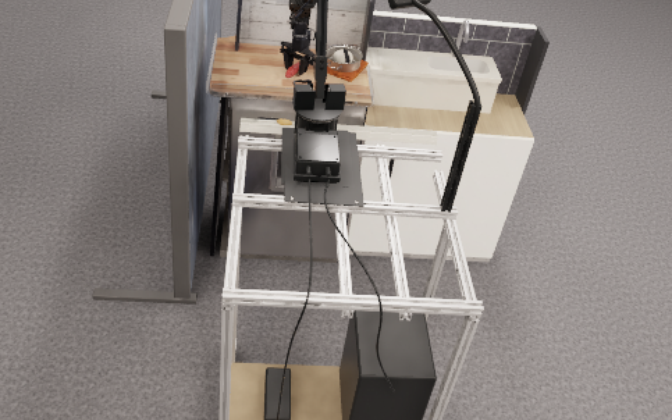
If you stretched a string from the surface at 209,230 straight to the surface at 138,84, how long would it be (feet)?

2.9

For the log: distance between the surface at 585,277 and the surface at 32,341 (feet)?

5.3

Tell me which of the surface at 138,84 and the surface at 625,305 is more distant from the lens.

surface at 138,84

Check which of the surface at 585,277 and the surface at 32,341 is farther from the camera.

surface at 585,277

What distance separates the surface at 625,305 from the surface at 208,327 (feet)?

4.1

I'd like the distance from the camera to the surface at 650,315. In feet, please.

7.0

